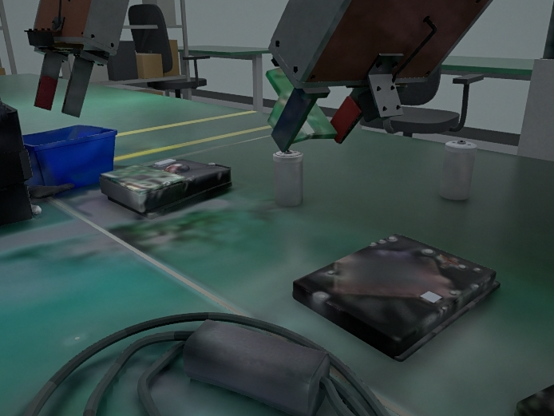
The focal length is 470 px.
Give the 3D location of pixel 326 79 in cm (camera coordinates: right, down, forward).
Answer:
(3.6, -9.3, 33.8)

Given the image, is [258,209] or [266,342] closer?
[266,342]

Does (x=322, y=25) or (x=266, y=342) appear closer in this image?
(x=266, y=342)

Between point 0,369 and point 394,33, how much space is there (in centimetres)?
34.3

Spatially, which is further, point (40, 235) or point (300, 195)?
point (300, 195)

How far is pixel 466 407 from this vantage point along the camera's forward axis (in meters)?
0.26

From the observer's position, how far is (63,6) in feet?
1.97

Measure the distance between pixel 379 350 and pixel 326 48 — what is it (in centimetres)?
20.1

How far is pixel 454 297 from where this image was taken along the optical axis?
0.34 m

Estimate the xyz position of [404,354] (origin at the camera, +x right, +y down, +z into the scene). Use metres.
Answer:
(0.081, 0.094, 0.299)

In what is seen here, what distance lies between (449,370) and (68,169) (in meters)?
0.52

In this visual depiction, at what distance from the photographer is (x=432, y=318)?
0.32m

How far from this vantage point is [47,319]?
0.34 m

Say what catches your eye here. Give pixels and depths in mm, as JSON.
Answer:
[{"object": "power adapter", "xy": [294, 365], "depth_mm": 251}, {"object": "hard drive", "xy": [397, 301], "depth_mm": 336}]

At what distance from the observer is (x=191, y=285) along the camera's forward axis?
1.267 ft

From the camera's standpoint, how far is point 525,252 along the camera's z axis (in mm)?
440

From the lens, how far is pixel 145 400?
257 mm

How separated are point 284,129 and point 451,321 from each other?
0.667ft
